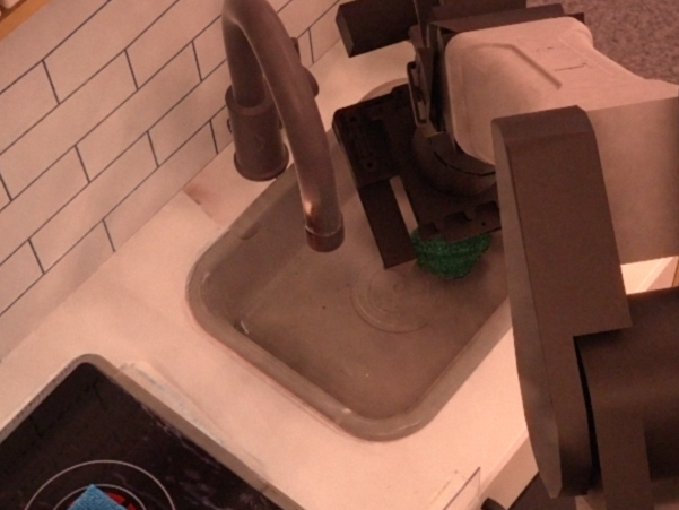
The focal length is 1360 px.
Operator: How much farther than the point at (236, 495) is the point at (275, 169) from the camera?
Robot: Close to 12.4 cm.
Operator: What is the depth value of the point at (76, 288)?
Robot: The camera is 85.5 cm from the point at (76, 288).
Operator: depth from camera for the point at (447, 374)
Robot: The depth is 79.8 cm.
